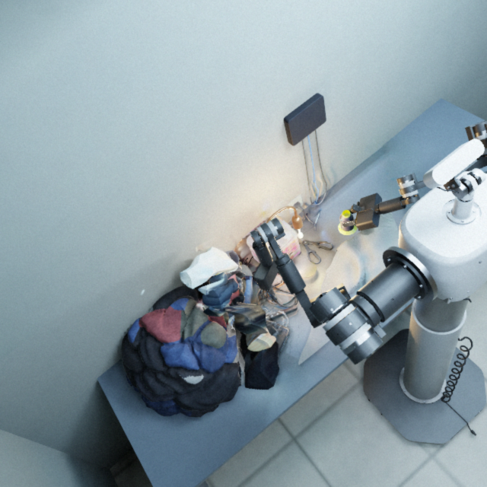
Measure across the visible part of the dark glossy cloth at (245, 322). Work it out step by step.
Actual size: about 11.4 cm
Edges: (244, 302), (247, 334)
Size in the image = sqrt((247 - 244)^2 + (334 - 302)^2) = 32 px
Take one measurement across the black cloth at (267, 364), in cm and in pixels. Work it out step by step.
Actual size: about 10.7 cm
Edges: (251, 363), (279, 366)
Size in the image = sqrt((279 - 251)^2 + (366 - 363)^2) = 28 px
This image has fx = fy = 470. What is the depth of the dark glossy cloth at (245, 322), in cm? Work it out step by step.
Depth = focal length * actual size / size in the image = 470 * 11.4 / 32 = 167.4 cm
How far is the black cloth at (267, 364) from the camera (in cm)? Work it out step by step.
Depth = focal length * actual size / size in the image = 470 * 10.7 / 28 = 179.6 cm
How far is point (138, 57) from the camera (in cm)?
123.1
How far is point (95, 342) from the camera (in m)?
1.79
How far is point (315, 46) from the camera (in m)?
1.61
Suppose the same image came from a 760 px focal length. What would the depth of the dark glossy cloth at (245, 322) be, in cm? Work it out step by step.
Depth = focal length * actual size / size in the image = 760 * 11.4 / 32 = 270.8 cm
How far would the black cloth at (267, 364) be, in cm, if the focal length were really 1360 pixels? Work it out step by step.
Depth = focal length * actual size / size in the image = 1360 * 10.7 / 28 = 519.7 cm
